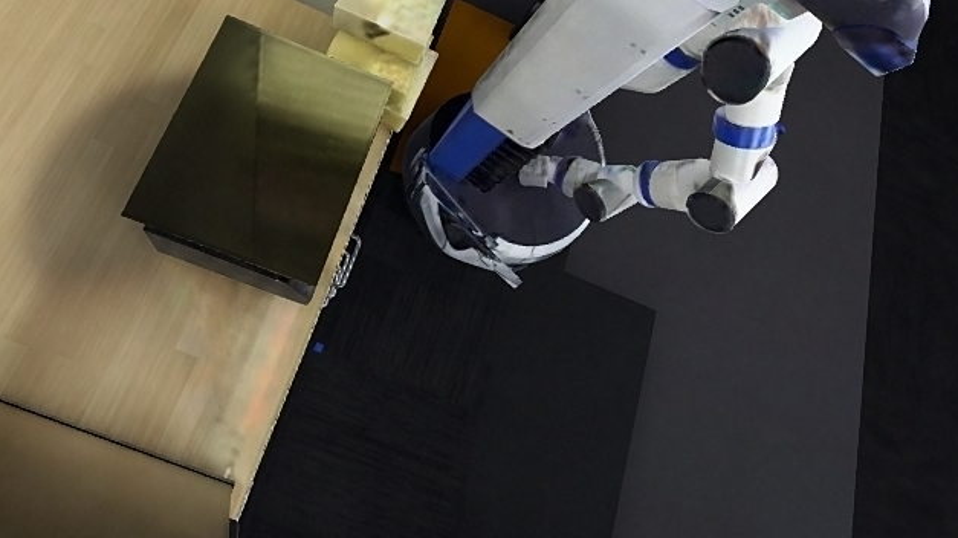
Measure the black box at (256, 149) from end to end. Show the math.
Physical span ~ 33.6 cm
Edges: (218, 252), (297, 42)
Apparent span = sqrt((297 - 218)**2 + (252 - 42)**2) = 224 px
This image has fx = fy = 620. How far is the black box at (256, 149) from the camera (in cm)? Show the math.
Distance from the camera = focal length * physical span / apparent span = 620 * 33.6 / 224 = 93.0 cm
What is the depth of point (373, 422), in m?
1.79
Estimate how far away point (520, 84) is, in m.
1.10
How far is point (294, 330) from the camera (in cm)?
99.3
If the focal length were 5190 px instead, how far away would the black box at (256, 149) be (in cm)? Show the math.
Distance from the camera = focal length * physical span / apparent span = 5190 * 33.6 / 224 = 778.5 cm
